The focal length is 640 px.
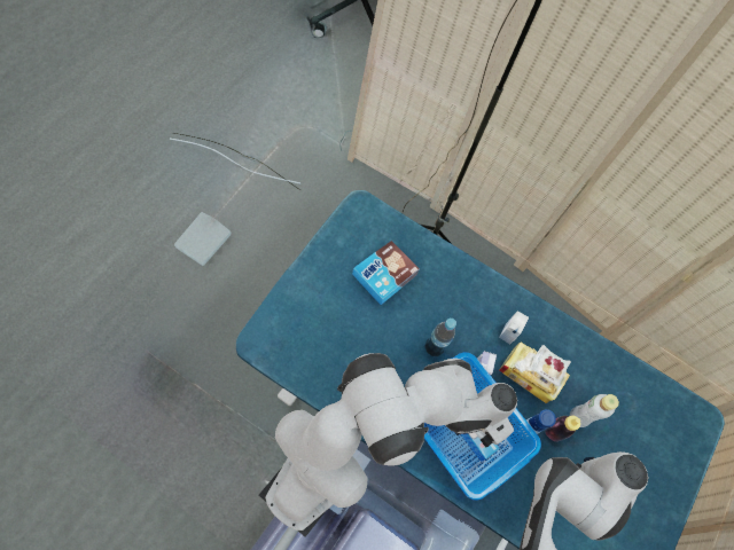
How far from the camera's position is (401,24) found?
2.245m

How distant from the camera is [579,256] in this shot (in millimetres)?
2599

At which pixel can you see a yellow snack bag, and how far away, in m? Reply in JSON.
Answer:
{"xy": [524, 363], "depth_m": 1.887}

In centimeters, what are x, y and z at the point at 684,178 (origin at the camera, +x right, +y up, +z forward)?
(98.6, 30.1, 198.5)

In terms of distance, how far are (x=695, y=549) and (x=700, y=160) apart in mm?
1357

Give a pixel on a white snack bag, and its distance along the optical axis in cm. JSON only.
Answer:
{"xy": [551, 369], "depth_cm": 186.0}

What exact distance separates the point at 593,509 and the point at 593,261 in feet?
4.870

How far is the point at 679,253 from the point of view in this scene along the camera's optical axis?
2.210 m

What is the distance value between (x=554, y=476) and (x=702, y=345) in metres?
1.465

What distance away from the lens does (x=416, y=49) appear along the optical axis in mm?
2292

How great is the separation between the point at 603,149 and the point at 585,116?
0.136m

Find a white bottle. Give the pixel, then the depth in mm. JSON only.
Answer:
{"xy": [593, 410], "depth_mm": 1795}

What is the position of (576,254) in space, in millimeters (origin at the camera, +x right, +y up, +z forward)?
(856, 82, 2610)

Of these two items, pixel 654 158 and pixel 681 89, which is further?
pixel 654 158

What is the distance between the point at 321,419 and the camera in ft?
4.060

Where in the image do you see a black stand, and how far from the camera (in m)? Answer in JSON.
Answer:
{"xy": [453, 194], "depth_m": 2.435}

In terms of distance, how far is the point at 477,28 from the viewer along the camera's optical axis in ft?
6.785

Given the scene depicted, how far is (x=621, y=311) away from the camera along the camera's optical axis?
8.698ft

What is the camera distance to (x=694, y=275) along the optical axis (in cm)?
222.5

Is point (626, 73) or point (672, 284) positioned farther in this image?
point (672, 284)

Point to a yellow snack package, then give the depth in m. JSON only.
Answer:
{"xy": [528, 385], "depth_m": 1.944}

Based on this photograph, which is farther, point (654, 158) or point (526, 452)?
point (654, 158)
